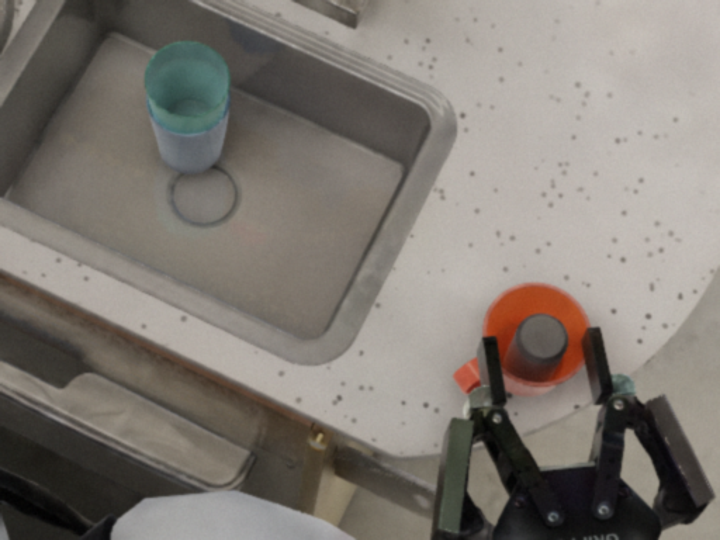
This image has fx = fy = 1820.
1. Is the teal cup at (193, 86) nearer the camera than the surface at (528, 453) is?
No.
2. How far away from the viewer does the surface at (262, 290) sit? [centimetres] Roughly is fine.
107cm.
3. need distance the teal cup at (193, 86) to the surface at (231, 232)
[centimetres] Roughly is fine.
9cm.
